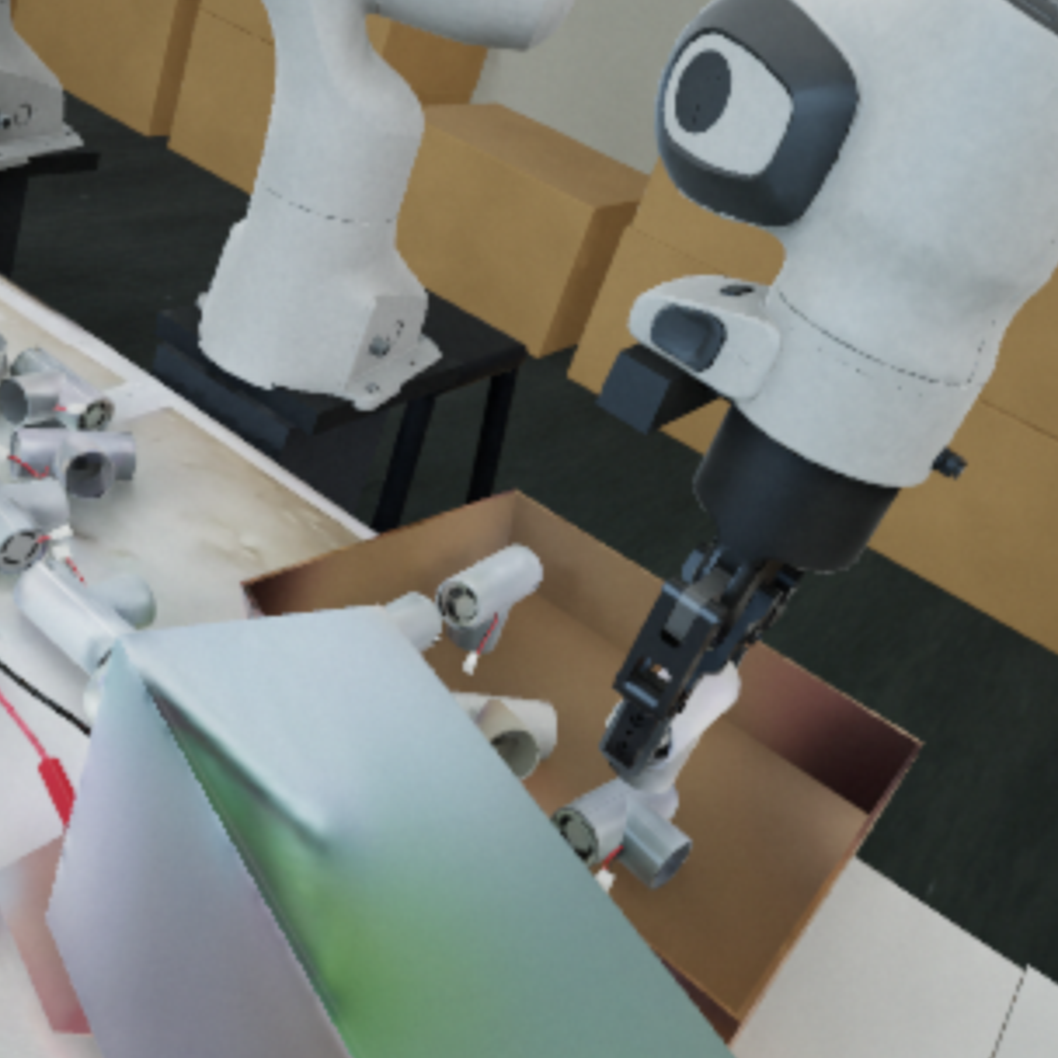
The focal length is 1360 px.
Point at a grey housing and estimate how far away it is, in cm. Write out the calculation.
Pixel: (71, 398)
Endpoints: (0, 386), (100, 392)
Span in pixels = √((100 − 0)² + (392 − 386)²) = 100 px
Actual span ≈ 6.7 cm
Depth = focal length × actual span ÷ span in pixels = 1360 × 6.7 ÷ 100 = 91.1 cm
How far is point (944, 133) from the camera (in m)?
0.459
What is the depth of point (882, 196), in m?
0.476
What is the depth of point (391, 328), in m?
1.094
